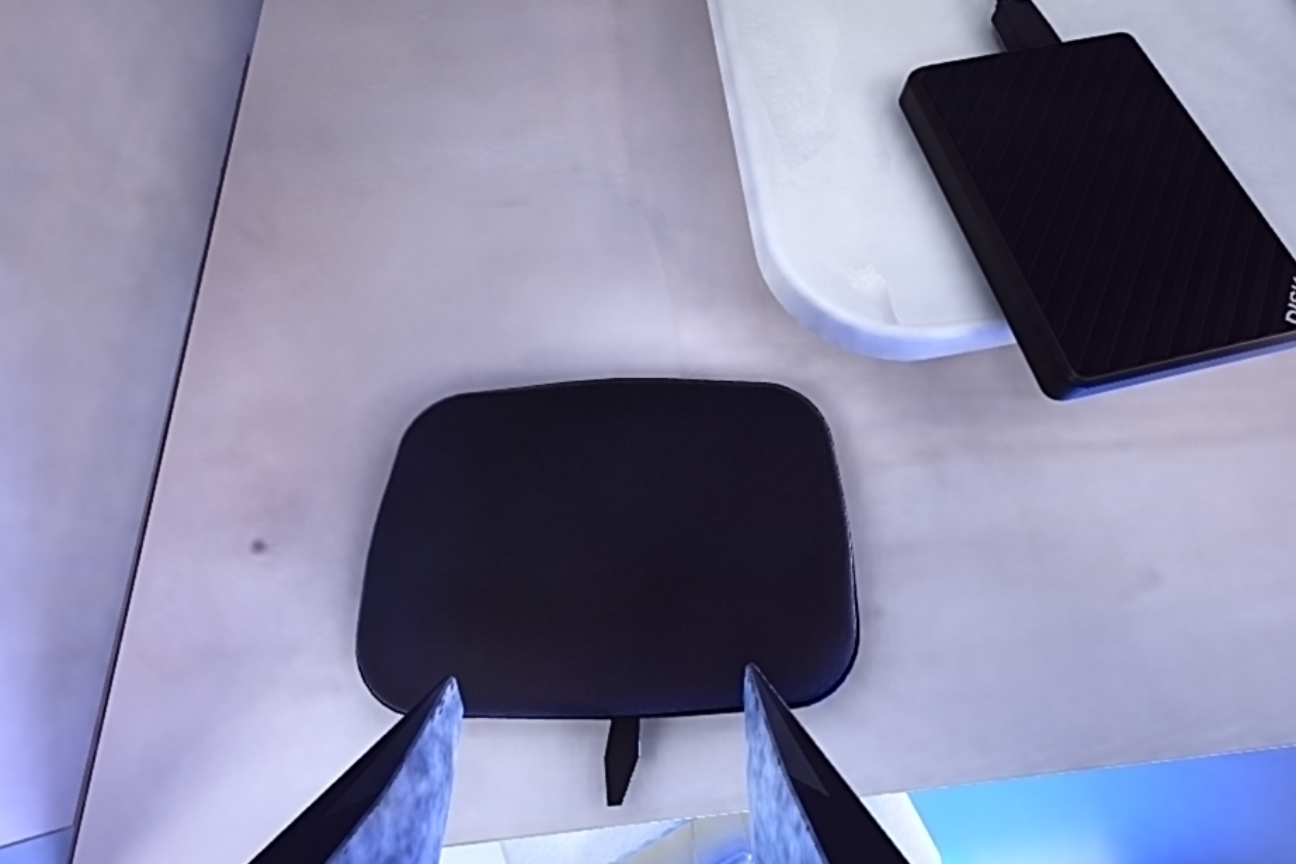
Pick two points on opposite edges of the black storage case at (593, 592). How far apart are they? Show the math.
Actual span ≈ 14.4 cm
Edges: (361, 592), (856, 592)
Apparent span = 856 - 361 = 495 px
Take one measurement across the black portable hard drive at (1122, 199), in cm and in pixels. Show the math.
Actual span ≈ 8.3 cm
Edges: (981, 270), (1217, 152)
Apparent span = √((1217 - 981)² + (270 - 152)²) = 264 px
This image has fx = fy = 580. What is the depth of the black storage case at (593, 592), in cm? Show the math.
Distance from the camera = focal length × actual span / apparent span = 580 × 14.4 / 495 = 16.9 cm
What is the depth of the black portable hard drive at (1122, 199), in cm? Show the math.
Distance from the camera = focal length × actual span / apparent span = 580 × 8.3 / 264 = 18.2 cm
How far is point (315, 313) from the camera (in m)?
0.235
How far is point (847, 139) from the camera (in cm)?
19.4
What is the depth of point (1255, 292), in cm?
15.8
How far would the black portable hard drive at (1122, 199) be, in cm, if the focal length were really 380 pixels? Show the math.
Distance from the camera = focal length × actual span / apparent span = 380 × 8.3 / 264 = 11.9 cm
